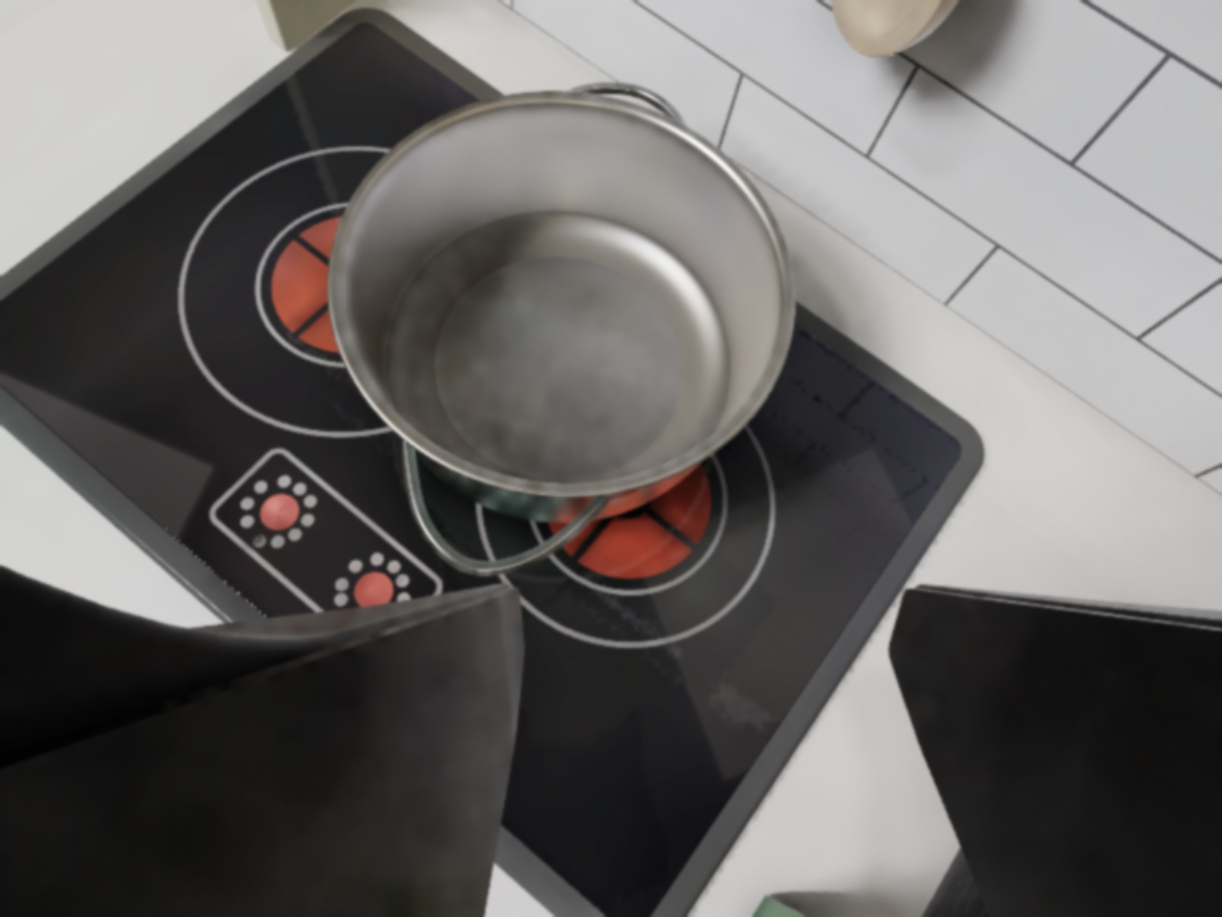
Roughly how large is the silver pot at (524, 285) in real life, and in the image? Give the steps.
Real span ≈ 12.0 cm
Opposite edges: (366, 400), (765, 201)
Apparent span = √((765 − 366)² + (400 − 201)²) = 446 px
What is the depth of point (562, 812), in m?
0.22
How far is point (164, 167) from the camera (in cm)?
28.1
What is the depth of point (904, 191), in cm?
26.8
